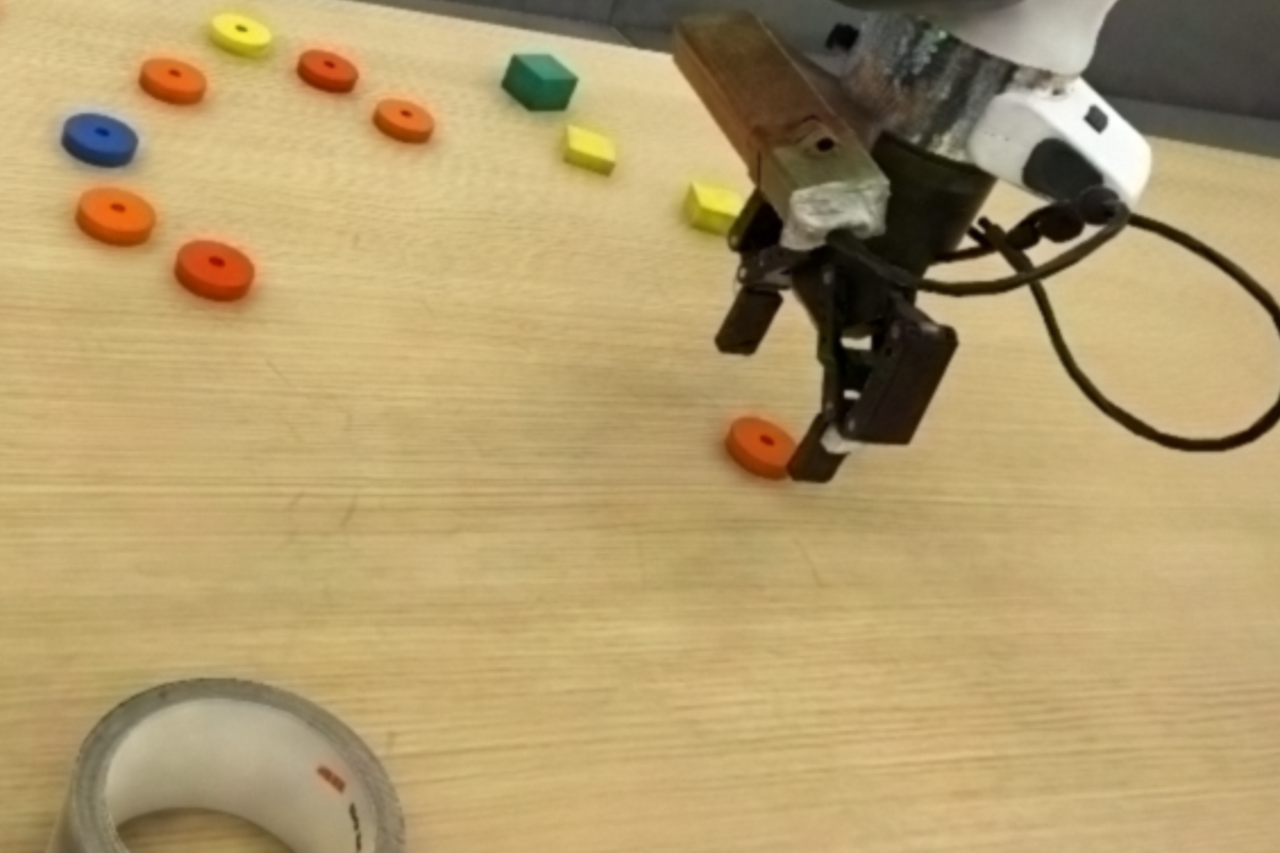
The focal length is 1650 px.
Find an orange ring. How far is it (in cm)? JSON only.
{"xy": [763, 457], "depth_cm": 78.0}
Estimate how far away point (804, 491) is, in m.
0.79
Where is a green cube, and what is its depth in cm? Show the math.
Pixel: (534, 82)
Endpoints: (502, 82), (575, 82)
Apparent size = 575 - 502 = 73 px
Physical size ≈ 4.8 cm
Distance from the camera = focal length · physical size / apparent size = 1650 · 4.8 / 73 = 108.5 cm
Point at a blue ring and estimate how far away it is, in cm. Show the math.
Pixel: (105, 150)
Endpoints: (62, 131), (135, 149)
Apparent size = √((135 - 62)² + (149 - 131)²) = 75 px
Physical size ≈ 3.6 cm
Distance from the camera = focal length · physical size / apparent size = 1650 · 3.6 / 75 = 79.2 cm
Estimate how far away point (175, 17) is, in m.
0.99
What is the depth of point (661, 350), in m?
0.85
